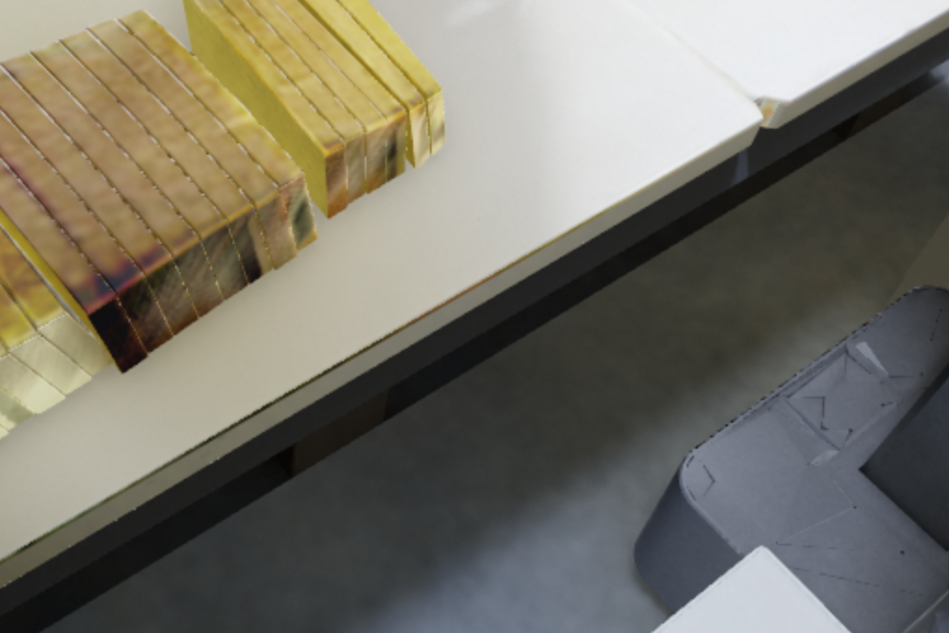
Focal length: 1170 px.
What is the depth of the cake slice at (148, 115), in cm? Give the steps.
Actual size ≈ 11.6 cm
Endpoints: (81, 30), (271, 269)
Size in pixels = √((271 - 81)² + (269 - 30)²) = 305 px
Distance from the camera = focal length × actual size / size in pixels = 1170 × 11.6 / 305 = 44.5 cm
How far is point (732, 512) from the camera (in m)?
1.226
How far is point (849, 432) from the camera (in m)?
1.303
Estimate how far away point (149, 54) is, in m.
0.433
